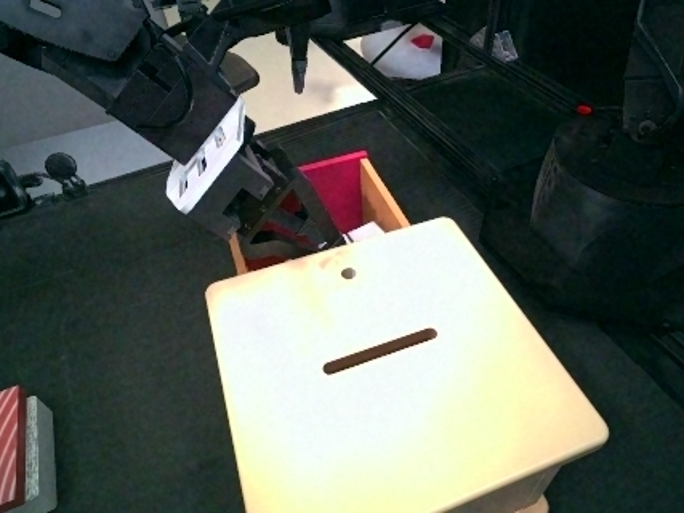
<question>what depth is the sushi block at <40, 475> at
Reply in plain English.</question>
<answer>30 centimeters or so.</answer>
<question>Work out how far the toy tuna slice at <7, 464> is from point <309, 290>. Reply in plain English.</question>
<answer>About 20 centimeters, straight-line.</answer>
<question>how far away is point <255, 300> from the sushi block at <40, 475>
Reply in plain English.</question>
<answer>roughly 17 centimeters</answer>
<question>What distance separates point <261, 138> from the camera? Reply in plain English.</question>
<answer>Its depth is about 57 centimeters.</answer>
